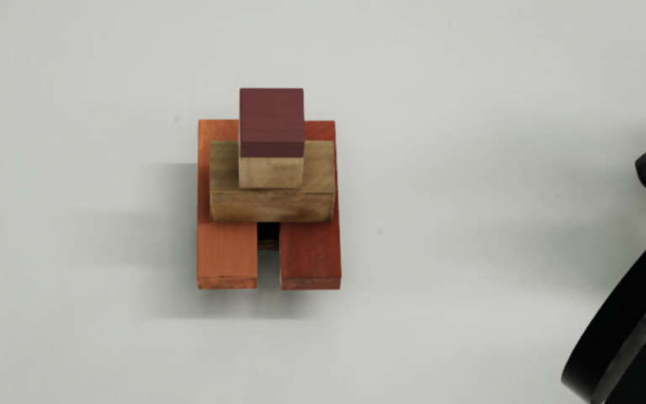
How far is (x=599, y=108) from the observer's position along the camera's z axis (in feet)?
3.147

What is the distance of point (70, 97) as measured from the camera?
3.108ft

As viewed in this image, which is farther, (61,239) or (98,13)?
(98,13)

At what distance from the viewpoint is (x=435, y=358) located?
2.894ft

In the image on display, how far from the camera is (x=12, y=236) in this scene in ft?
2.967

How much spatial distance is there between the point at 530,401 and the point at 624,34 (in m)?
0.229

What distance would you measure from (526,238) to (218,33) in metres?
0.204

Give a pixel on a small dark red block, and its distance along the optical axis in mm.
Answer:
[267, 127], 804 mm

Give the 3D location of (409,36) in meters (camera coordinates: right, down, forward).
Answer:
(0.047, -0.091, 0.977)

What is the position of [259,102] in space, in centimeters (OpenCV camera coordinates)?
(-2.9, -4.5, 81.1)

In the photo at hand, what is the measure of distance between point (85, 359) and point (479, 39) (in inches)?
11.09

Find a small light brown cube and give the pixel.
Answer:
(269, 172)

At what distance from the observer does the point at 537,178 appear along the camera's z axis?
93.6 centimetres

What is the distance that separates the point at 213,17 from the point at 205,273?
186mm

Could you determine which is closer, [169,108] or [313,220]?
[313,220]

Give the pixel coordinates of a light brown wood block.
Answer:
[296, 208]

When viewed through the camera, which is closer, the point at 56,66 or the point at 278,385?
the point at 278,385

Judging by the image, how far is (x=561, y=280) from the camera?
907 mm

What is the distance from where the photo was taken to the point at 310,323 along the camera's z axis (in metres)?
0.888

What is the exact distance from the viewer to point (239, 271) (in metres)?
0.851
